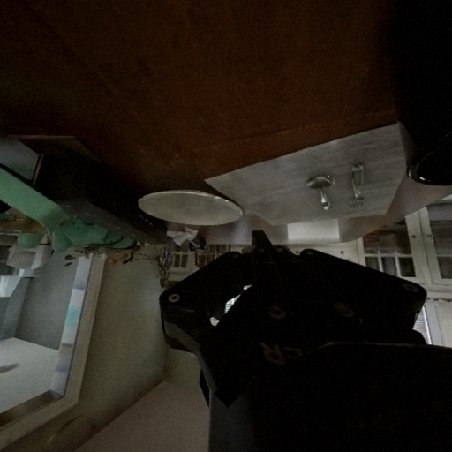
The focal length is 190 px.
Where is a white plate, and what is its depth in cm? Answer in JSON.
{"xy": [170, 207], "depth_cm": 45.2}
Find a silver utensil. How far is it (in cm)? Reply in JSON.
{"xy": [317, 182], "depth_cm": 31.4}
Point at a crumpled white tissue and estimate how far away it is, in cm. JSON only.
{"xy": [187, 233], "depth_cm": 72.8}
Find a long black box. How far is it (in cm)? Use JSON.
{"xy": [96, 200], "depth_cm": 28.4}
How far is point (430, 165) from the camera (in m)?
0.120
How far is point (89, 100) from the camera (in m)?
0.182
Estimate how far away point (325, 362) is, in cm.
3.7
